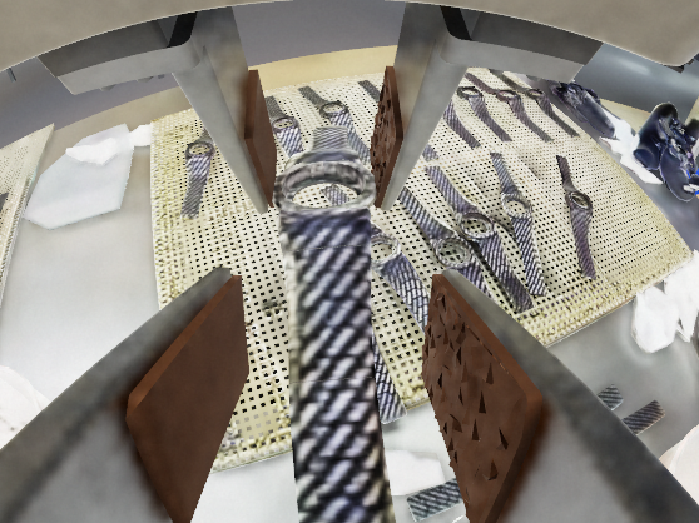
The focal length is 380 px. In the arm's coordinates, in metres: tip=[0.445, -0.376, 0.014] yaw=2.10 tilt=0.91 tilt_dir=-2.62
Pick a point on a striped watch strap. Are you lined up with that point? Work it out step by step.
Striped watch strap: at (325, 287)
Spot straight below the gripper: (334, 340)
Offset right in the picture ≈ -0.003 m
Offset up in the picture ≈ 0.015 m
Picture right, in the arm's axes = (cos(yaw), sin(yaw)) = (cos(2.10), sin(2.10)) = (-0.505, 0.863)
Picture up, in the arm's axes = (-sin(yaw), cos(yaw)) = (-0.863, -0.505)
Move = offset right × picture right + offset up × picture up = -0.003 × (-0.505, 0.863) + 0.015 × (-0.863, -0.505) = (-0.011, -0.010) m
Goal = tip + move = (0.445, -0.376) + (-0.011, -0.010) = (0.434, -0.386) m
Length of the move = √((-0.011)² + (-0.010)²) = 0.015 m
Lined up (within 0.02 m)? 0.015 < 0.02, so yes
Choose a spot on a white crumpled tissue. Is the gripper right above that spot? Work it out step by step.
White crumpled tissue: at (679, 319)
Spot straight below the gripper: (334, 340)
Offset right in the picture ≈ 0.380 m
Offset up in the picture ≈ 0.102 m
Picture right, in the arm's axes = (cos(yaw), sin(yaw)) = (cos(2.10), sin(2.10)) = (-0.505, 0.863)
Picture up, in the arm's axes = (-sin(yaw), cos(yaw)) = (-0.863, -0.505)
Move = offset right × picture right + offset up × picture up = 0.380 × (-0.505, 0.863) + 0.102 × (-0.863, -0.505) = (-0.280, 0.276) m
Goal = tip + move = (0.445, -0.376) + (-0.280, 0.276) = (0.165, -0.100) m
Length of the move = √((-0.280)² + 0.276²) = 0.393 m
Lined up (within 0.02 m)? 0.393 ≥ 0.02, so no
